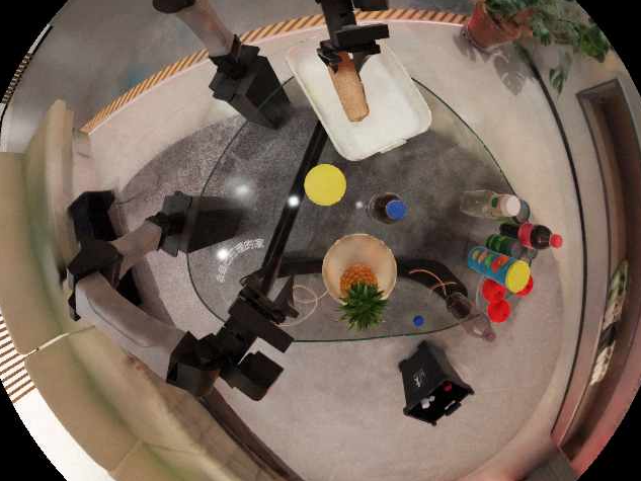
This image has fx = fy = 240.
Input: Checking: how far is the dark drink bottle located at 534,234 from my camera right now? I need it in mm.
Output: 409 millimetres
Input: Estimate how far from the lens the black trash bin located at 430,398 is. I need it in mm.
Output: 754 millimetres
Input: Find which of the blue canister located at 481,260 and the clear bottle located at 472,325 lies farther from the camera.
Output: the blue canister
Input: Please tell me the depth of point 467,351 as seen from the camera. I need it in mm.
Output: 1039 millimetres
